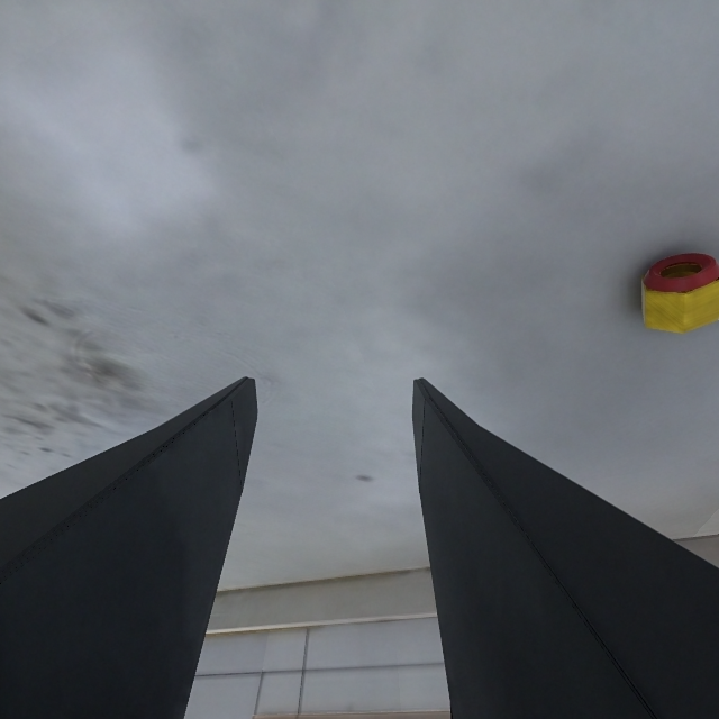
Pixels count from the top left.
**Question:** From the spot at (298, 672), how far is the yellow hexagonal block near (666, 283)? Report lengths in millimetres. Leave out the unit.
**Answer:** 497

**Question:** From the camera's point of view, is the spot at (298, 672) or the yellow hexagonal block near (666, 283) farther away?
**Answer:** spot at (298, 672)

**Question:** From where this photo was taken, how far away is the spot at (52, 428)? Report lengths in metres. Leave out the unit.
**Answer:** 0.192

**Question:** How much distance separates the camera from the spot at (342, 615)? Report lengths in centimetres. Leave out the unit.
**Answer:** 34.5

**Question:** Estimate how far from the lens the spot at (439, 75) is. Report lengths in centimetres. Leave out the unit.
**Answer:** 9.0

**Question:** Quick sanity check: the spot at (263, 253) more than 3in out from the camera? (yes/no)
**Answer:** yes

